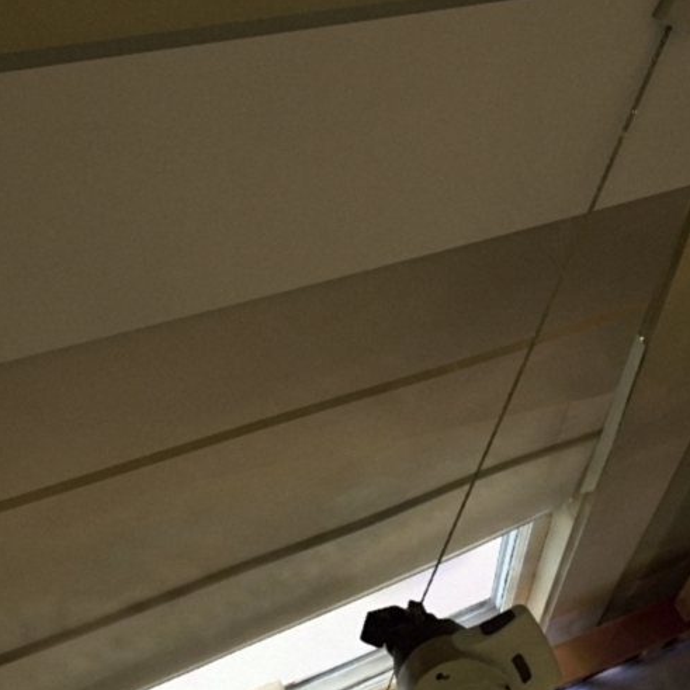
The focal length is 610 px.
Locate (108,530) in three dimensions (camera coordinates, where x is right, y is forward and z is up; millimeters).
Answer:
(-205, 561, -163)

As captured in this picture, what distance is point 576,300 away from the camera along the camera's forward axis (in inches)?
21.66

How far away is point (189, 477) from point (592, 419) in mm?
471

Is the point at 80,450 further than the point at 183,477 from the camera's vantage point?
No

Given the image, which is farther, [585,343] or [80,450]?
[585,343]

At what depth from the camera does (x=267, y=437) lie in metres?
0.544

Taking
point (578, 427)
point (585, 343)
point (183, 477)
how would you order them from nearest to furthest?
point (183, 477)
point (585, 343)
point (578, 427)

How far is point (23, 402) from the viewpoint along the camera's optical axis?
16.99 inches

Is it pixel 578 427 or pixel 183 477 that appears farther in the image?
pixel 578 427

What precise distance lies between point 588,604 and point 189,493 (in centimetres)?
96.6

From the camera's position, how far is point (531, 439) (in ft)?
2.318

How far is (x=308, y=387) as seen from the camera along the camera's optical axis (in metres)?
0.513

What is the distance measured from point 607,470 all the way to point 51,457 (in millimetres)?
677

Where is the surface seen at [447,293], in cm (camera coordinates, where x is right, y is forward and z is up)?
(8.4, 48.7, 4.2)

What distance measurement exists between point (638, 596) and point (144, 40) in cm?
142.3

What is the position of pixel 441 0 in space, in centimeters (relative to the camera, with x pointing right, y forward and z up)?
(5.7, 34.4, 19.8)

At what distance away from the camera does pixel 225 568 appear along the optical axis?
66.5 cm

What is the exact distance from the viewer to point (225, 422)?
1.676ft

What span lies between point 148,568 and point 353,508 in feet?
0.692

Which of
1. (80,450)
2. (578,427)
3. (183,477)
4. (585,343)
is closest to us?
(80,450)

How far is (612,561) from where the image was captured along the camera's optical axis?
3.497 ft

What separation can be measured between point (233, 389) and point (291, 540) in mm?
257

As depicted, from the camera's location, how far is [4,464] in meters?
0.465
